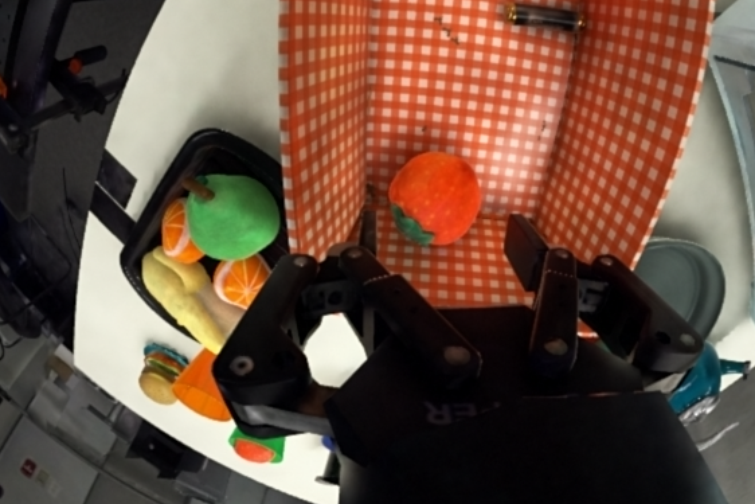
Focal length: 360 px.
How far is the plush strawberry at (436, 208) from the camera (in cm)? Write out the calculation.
True size ≈ 5.5 cm
Endpoints: (428, 152), (442, 244)
Size in the image = √((442 - 428)² + (244 - 152)²) = 93 px
Depth = focal length × true size / size in the image = 360 × 5.5 / 93 = 21.3 cm
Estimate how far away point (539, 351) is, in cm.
7.5
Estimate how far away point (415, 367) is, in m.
0.08
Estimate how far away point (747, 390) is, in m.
0.53
